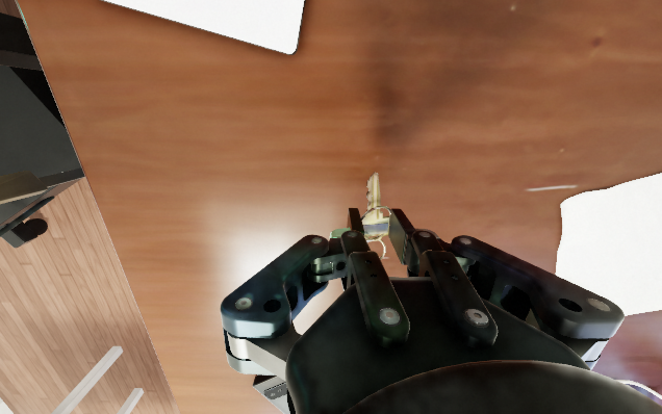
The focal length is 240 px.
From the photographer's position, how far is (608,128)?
20.2 cm

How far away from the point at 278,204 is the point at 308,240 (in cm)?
12.4

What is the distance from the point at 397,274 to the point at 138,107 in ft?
0.929

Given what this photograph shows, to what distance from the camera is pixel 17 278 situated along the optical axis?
1.236m

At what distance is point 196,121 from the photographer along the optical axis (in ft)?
0.674

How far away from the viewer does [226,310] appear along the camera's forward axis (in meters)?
0.078

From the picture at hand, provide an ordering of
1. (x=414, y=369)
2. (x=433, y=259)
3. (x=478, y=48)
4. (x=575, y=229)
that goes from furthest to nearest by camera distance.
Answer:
(x=575, y=229) > (x=478, y=48) > (x=433, y=259) > (x=414, y=369)

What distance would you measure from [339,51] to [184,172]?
0.168 m

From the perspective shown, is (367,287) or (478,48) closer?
(367,287)

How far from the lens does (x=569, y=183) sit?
22.1cm

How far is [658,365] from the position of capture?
31.1 centimetres

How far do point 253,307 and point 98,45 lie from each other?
0.241 m

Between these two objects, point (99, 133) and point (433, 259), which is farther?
point (99, 133)

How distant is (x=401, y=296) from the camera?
8.7 cm

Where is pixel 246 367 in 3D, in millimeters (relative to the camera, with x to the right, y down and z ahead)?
(-29, 55, 83)

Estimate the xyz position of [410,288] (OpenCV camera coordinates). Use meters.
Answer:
(0.030, 0.030, 0.091)

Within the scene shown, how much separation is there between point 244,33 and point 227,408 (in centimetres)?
46.9

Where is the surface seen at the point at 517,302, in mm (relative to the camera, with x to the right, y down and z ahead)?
(83, 43, 109)

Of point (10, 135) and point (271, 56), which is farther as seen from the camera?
point (10, 135)

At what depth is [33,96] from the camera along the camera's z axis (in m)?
0.697

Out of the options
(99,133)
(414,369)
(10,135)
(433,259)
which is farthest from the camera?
(10,135)

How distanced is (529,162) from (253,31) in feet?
0.815

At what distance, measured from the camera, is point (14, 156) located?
761mm
